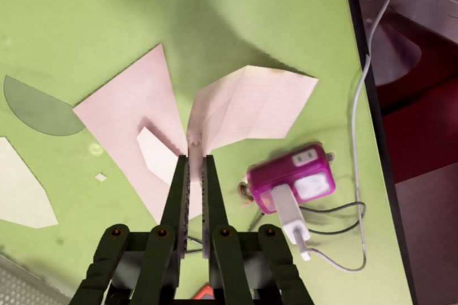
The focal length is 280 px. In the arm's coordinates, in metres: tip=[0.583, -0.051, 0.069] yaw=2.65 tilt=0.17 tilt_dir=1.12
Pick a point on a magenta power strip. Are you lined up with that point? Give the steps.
Magenta power strip: at (304, 176)
Where the gripper would land: (196, 91)
Error right in the image ≈ 0.129 m
Error up in the image ≈ -0.099 m
Image right, in the arm's axes = (cos(yaw), sin(yaw)) = (cos(2.65), sin(2.65)) = (-0.882, 0.472)
Image up, in the arm's axes = (-sin(yaw), cos(yaw)) = (-0.472, -0.882)
Move = error right × image right + error up × image up = 0.129 × (-0.882, 0.472) + (-0.099) × (-0.472, -0.882) = (-0.067, 0.148) m
New position = tip + move = (0.583, -0.051) + (-0.067, 0.148) = (0.516, 0.097) m
Length of the move = √((-0.067)² + 0.148²) = 0.162 m
Lined up (within 0.02 m)? 0.162 ≥ 0.02, so no
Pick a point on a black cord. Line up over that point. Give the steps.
Black cord: at (311, 210)
Where the gripper would land: (196, 91)
Error right in the image ≈ 0.151 m
Error up in the image ≈ -0.161 m
Image right, in the arm's axes = (cos(yaw), sin(yaw)) = (cos(2.65), sin(2.65)) = (-0.882, 0.472)
Image up, in the arm's axes = (-sin(yaw), cos(yaw)) = (-0.472, -0.882)
Move = error right × image right + error up × image up = 0.151 × (-0.882, 0.472) + (-0.161) × (-0.472, -0.882) = (-0.057, 0.213) m
New position = tip + move = (0.583, -0.051) + (-0.057, 0.213) = (0.526, 0.162) m
Length of the move = √((-0.057)² + 0.213²) = 0.220 m
Already lined up (within 0.02 m)? 0.220 ≥ 0.02, so no
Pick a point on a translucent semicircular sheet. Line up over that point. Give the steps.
Translucent semicircular sheet: at (44, 117)
Where the gripper would land: (196, 91)
Error right in the image ≈ -0.176 m
Error up in the image ≈ -0.034 m
Image right, in the arm's axes = (cos(yaw), sin(yaw)) = (cos(2.65), sin(2.65)) = (-0.882, 0.472)
Image up, in the arm's axes = (-sin(yaw), cos(yaw)) = (-0.472, -0.882)
Move = error right × image right + error up × image up = -0.176 × (-0.882, 0.472) + (-0.034) × (-0.472, -0.882) = (0.171, -0.053) m
New position = tip + move = (0.583, -0.051) + (0.171, -0.053) = (0.754, -0.104) m
Length of the move = √(0.171² + (-0.053)²) = 0.179 m
Already lined up (within 0.02 m)? 0.179 ≥ 0.02, so no
